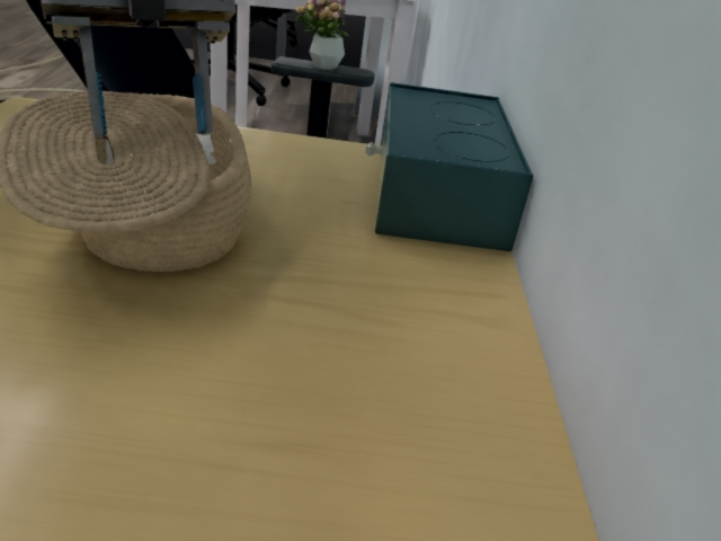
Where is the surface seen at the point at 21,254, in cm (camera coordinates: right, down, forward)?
(-28.2, -1.4, 53.2)

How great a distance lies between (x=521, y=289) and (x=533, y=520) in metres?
0.252

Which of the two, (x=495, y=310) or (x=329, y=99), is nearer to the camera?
(x=495, y=310)

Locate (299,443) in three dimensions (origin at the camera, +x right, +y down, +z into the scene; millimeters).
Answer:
(-38, 107, 396)

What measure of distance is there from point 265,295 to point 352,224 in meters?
0.156

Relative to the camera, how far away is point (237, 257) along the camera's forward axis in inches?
22.35

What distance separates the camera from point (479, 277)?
0.589m

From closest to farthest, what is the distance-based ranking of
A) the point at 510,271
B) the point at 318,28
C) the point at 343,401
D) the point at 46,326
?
the point at 343,401, the point at 46,326, the point at 510,271, the point at 318,28

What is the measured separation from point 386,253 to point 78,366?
29.0cm

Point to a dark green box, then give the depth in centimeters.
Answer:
(469,191), 60.3 centimeters

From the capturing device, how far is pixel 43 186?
461mm

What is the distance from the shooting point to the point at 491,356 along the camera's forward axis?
19.38 inches

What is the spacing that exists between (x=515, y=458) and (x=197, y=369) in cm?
22.0

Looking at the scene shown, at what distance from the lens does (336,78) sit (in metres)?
1.481

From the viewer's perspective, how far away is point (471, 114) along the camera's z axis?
2.417ft

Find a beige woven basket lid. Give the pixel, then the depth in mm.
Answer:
(157,139), 543 mm

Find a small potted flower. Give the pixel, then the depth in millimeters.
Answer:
(323, 53), 1459 millimeters

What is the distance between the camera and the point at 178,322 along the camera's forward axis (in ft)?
1.577

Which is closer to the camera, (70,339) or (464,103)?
(70,339)

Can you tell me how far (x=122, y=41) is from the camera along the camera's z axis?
129.3cm
